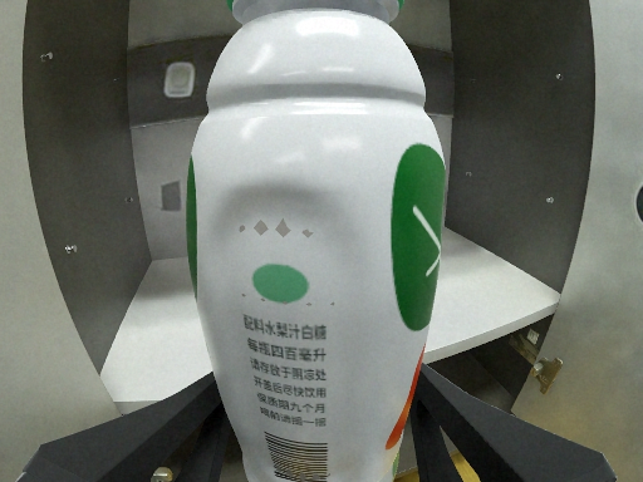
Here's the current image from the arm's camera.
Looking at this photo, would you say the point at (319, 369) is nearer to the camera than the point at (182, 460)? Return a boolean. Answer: true
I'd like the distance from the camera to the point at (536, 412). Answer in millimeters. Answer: 324 millimeters
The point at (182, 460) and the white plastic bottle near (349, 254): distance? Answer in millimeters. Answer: 445 millimeters
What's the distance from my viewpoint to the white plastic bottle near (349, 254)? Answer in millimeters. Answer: 48 millimeters
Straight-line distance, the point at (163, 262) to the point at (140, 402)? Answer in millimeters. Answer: 277 millimeters
